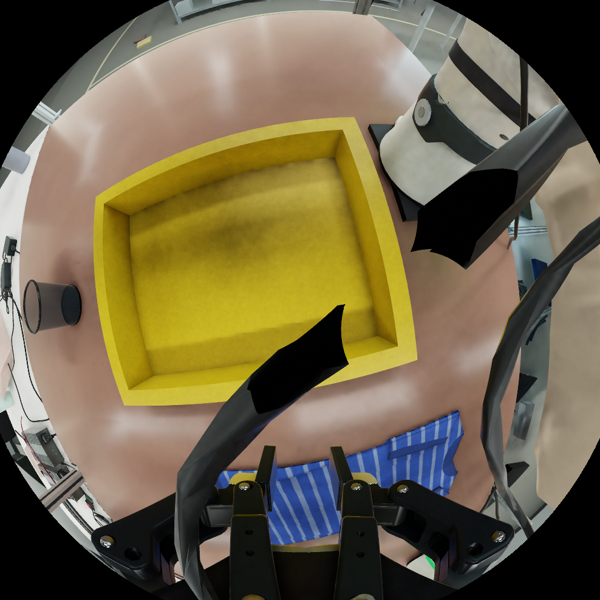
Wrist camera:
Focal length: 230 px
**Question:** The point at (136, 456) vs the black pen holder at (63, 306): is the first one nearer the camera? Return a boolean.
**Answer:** false

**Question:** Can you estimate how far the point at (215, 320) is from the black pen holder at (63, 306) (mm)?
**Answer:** 295 mm

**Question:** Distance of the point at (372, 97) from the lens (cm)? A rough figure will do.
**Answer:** 28 cm

